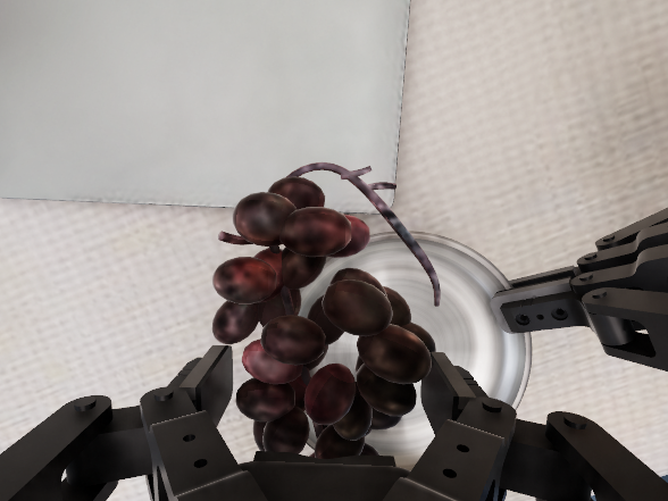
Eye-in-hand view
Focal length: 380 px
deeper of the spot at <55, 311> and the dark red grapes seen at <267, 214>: spot at <55, 311>
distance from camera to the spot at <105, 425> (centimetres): 9.3
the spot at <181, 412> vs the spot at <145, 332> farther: spot at <145, 332>
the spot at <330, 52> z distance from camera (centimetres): 26.3
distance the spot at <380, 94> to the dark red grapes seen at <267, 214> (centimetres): 18.1
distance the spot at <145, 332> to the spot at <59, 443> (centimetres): 24.0
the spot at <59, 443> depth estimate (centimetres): 8.0
